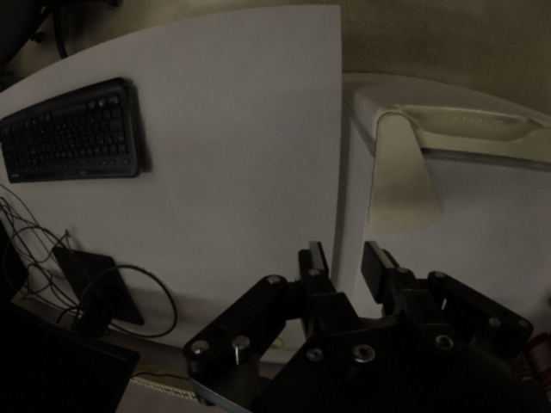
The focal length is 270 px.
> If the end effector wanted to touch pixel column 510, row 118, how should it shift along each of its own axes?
7.9 inches to the right; 4.2 inches up; 3.0 inches forward
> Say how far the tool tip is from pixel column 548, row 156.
about 10.4 inches
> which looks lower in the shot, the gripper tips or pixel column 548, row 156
the gripper tips
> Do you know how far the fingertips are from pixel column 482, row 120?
about 8.3 inches
